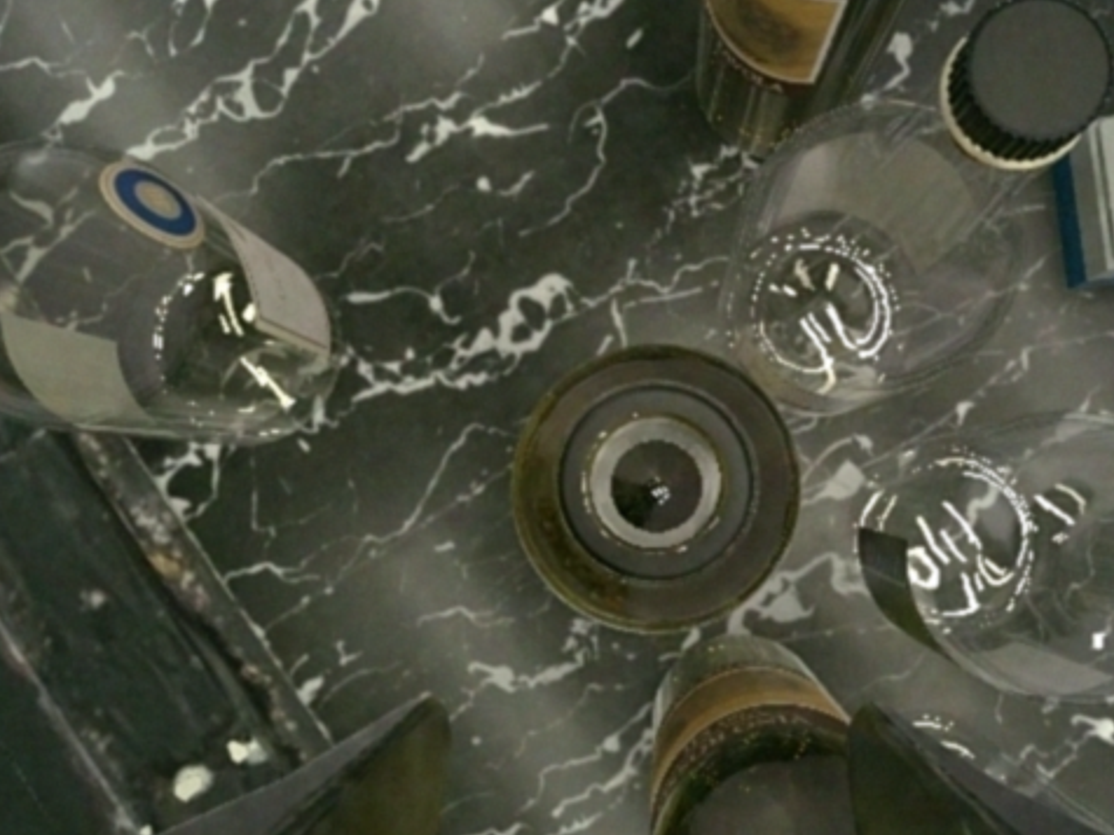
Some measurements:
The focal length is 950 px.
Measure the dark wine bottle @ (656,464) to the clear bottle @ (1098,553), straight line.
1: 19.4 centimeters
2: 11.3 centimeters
1: 19.4 centimeters

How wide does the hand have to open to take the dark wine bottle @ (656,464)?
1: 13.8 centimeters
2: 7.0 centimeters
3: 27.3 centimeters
2: 7.0 centimeters

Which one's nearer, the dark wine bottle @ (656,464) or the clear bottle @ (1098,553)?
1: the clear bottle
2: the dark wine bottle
1: the clear bottle

